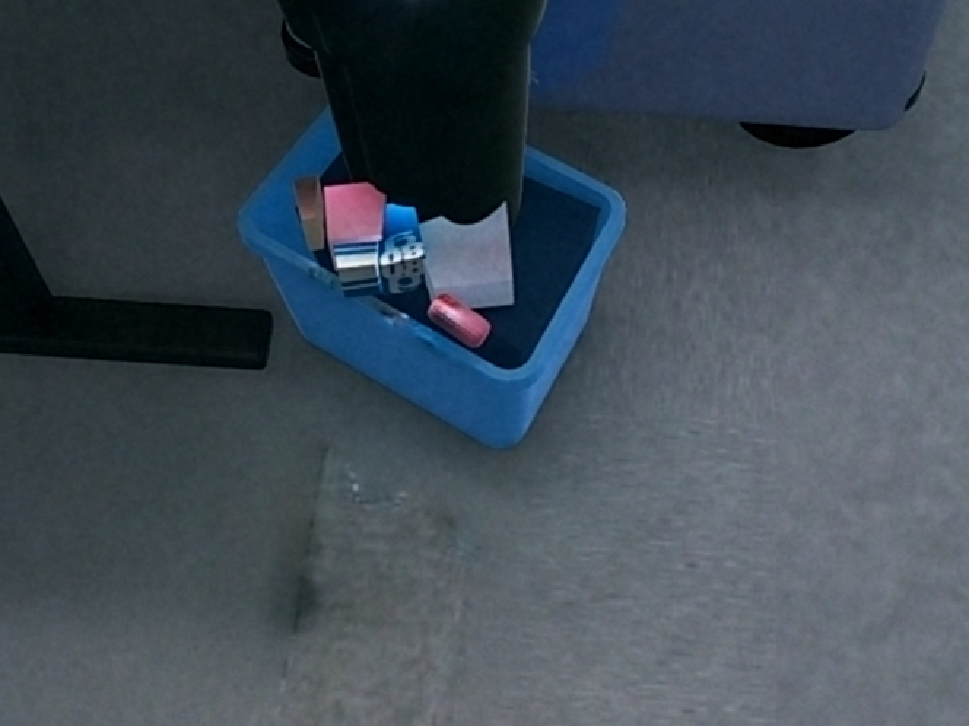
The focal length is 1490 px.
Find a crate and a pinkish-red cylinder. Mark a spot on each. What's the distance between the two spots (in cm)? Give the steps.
Crate: at (331, 302), depth ≈ 154.9 cm
Pinkish-red cylinder: at (472, 336), depth ≈ 142.4 cm
Gap in the image plane ≈ 16.2 cm
Depth gap = 154.9 - 142.4 = 12.5 cm
Distance = √(gap in the image plane² + depth gap²) = √(16.2² + 12.5²) = 20.5 cm
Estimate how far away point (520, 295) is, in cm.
149.2
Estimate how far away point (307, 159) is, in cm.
157.8
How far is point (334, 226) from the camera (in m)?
1.447
